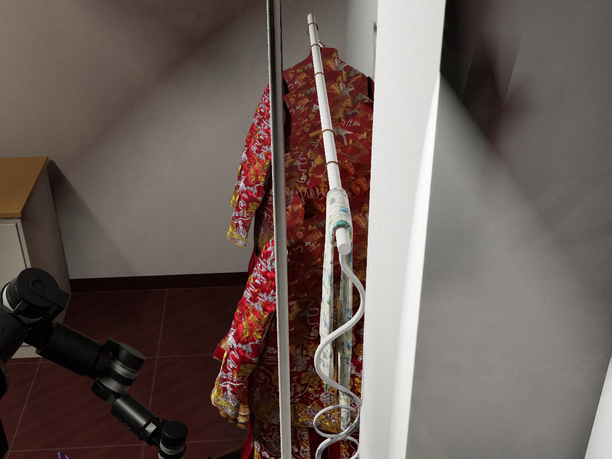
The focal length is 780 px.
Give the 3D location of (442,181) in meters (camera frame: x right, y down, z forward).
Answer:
(0.154, -0.054, 0.884)

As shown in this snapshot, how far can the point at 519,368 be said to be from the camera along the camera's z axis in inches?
40.99

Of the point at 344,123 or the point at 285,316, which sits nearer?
the point at 285,316

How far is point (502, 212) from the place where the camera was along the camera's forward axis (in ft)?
2.990

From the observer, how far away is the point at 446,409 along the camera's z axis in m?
1.072

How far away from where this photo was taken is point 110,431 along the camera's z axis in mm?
3613

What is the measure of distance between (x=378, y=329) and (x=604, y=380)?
0.385m

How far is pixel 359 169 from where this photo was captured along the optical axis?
73.81 inches

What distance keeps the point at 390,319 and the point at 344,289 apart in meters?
0.449

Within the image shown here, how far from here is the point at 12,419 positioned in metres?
3.680

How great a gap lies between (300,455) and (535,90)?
1.440 m

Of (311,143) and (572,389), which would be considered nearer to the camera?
(572,389)

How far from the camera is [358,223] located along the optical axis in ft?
5.745

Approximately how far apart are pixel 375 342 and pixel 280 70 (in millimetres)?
827

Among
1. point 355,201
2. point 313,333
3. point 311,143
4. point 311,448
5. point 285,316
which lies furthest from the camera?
point 311,143

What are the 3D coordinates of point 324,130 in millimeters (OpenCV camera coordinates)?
(44, -235, 1853)

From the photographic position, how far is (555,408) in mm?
1085
